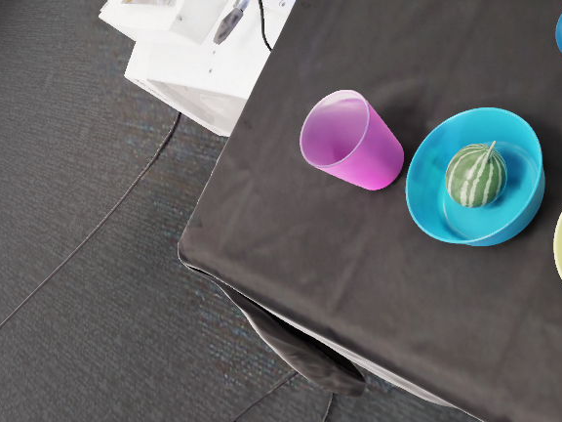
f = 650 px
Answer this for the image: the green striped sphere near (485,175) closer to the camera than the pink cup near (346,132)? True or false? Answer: True.
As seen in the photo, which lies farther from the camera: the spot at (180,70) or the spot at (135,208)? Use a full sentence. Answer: Of the spot at (180,70) and the spot at (135,208), the one farther from the camera is the spot at (135,208).
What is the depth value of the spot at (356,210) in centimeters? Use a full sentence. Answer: Looking through the camera, the spot at (356,210) is about 64.9 centimetres away.
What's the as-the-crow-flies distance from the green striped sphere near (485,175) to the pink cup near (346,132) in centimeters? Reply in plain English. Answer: Straight-line distance, the green striped sphere near (485,175) to the pink cup near (346,132): 17.0 centimetres.
